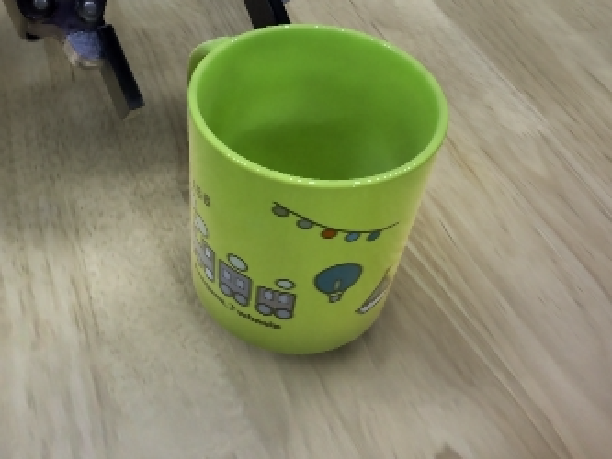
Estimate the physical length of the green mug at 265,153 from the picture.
Looks like 12.4 centimetres.

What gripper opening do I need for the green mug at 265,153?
About 7.9 centimetres.

